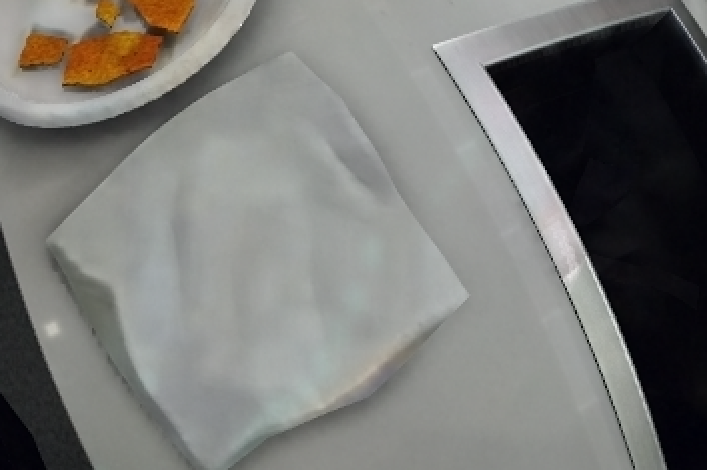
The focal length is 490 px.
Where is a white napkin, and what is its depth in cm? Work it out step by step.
Location: (241, 197)
Opposite edges: (112, 358), (390, 179)
Apparent size = sqrt((390 - 112)**2 + (358 - 179)**2) = 331 px
Real size ~ 12.5 cm
Depth = focal length * real size / apparent size = 490 * 12.5 / 331 = 18.5 cm
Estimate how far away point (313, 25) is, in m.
0.199
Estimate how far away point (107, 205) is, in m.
0.181
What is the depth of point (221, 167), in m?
0.184
